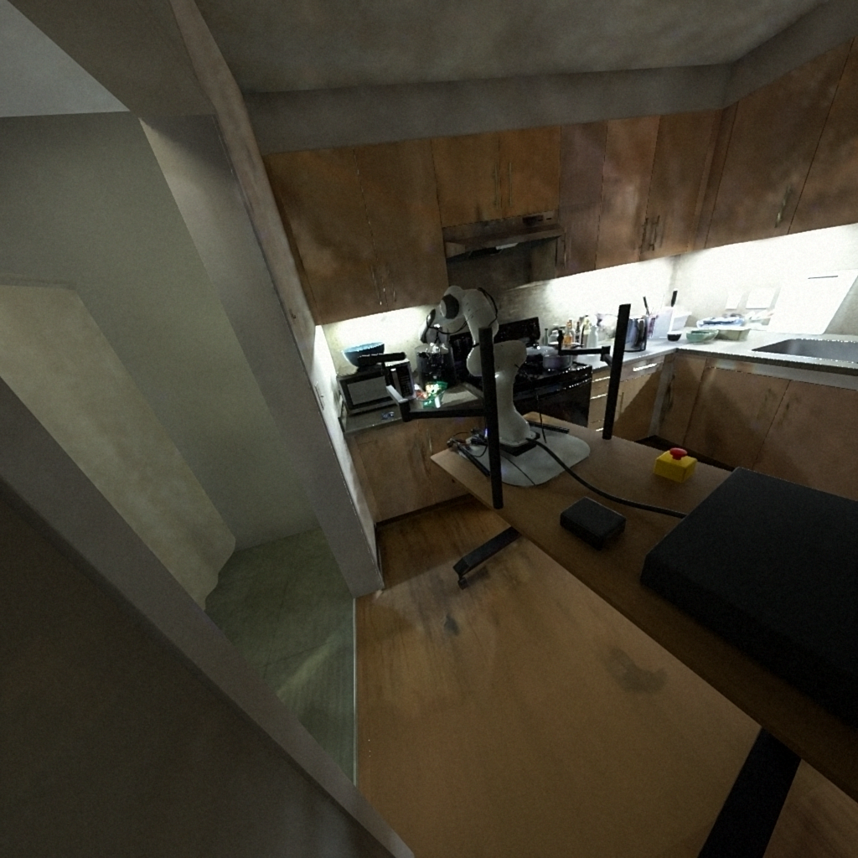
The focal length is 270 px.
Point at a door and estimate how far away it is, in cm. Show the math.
Pixel: (479, 197)
Edges: (435, 183), (500, 176)
Span in pixels = sqrt((500 - 435)^2 + (183 - 176)^2) = 65 px
Physical span: about 38.5 cm
Depth = focal length * physical span / span in pixels = 270 * 38.5 / 65 = 159.9 cm
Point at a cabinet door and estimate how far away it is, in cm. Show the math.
Pixel: (342, 212)
Edges: (295, 240), (369, 224)
Span in pixels = sqrt((369 - 295)^2 + (240 - 224)^2) = 76 px
Physical span: about 40.1 cm
Depth = focal length * physical span / span in pixels = 270 * 40.1 / 76 = 142.5 cm
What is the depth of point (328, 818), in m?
0.431
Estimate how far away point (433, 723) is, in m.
1.070
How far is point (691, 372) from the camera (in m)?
1.931
